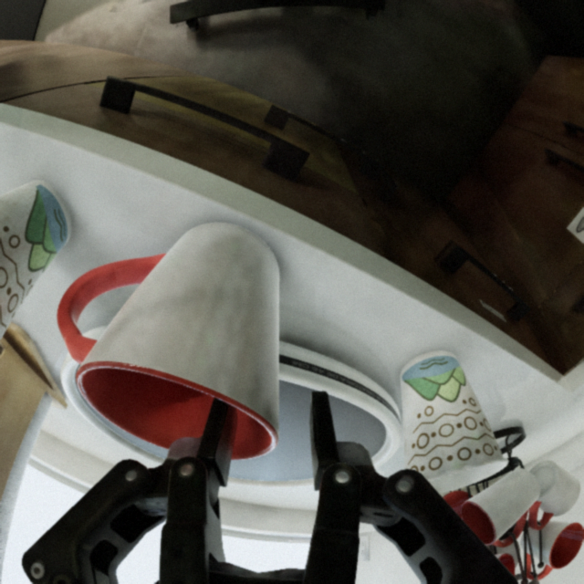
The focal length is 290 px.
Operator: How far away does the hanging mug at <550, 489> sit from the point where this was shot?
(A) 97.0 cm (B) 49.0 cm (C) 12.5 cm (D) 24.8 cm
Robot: D
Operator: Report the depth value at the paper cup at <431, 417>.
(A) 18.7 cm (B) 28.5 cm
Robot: A
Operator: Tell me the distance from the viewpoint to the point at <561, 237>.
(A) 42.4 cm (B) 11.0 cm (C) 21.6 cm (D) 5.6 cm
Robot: A
